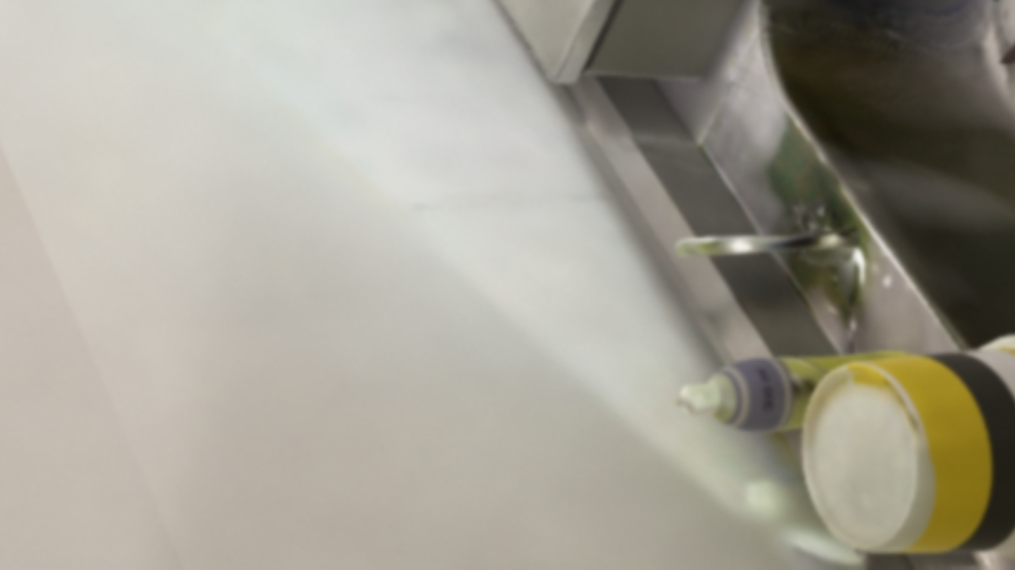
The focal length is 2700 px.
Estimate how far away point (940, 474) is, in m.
2.10
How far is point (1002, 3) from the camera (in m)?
2.62
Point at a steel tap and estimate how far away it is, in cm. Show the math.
Pixel: (841, 241)
Opposite edges: (676, 248), (859, 237)
Apparent size = sqrt((859 - 676)^2 + (248 - 237)^2) = 183 px
Physical size ≈ 15.5 cm
Depth = focal length * physical size / apparent size = 2700 * 15.5 / 183 = 228.7 cm
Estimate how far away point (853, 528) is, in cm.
216.8
